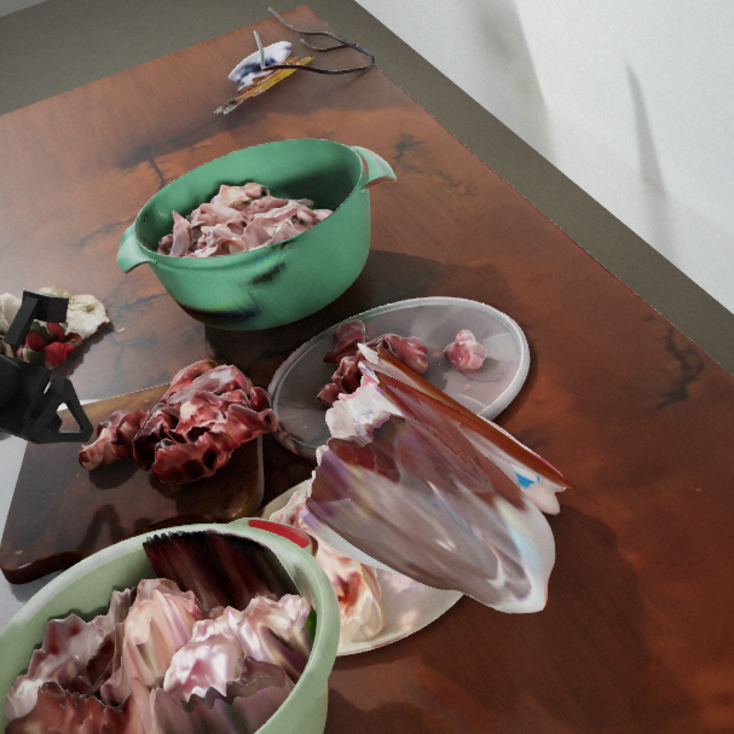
* **the green bowl near [283, 275] observed depth:** 1.43m.
* **camera-to-raw meat near [154, 642] distance:** 0.97m.
* **camera range to the spot at pixel [229, 412]:** 1.27m.
* **the spot at pixel [472, 328] to the spot at pixel [236, 593] depth separation:** 0.35m.
* **camera depth of the spot at pixel [174, 223]:** 1.61m.
* **depth of the spot at pixel [491, 319]:** 1.41m.
* **3D dist the green bowl near [283, 275] to the spot at pixel [174, 223]:** 0.25m.
